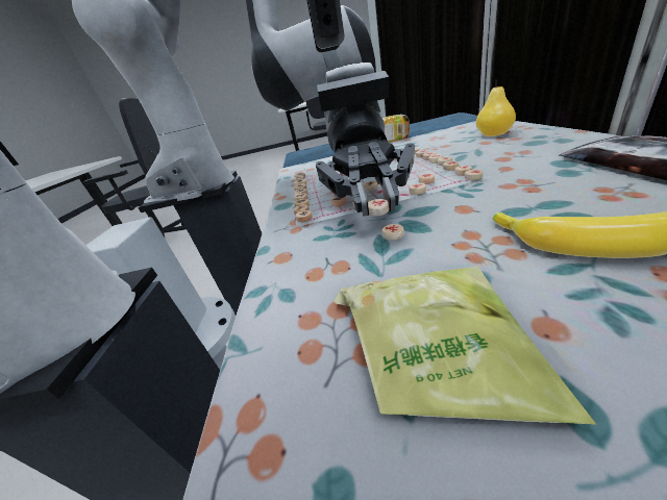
> Depth estimate for the yellow pear at column 497, row 104, please. I need it in m. Number only.
0.556
> dist the green snack bag at column 438, row 320 to the yellow pear at column 497, row 104 (m)? Number only.
0.578
> Is it the dark brown snack packet at column 607, row 153 or the green snack bag at column 438, row 320 that's farther from the camera?
dark brown snack packet
> Please report the distance between the lens and the yellow banana at column 581, row 238. I need it in m. Number only.
0.221
> Estimate the distance between the camera and the spot at column 124, row 36. I need it in m. Number only.
0.468
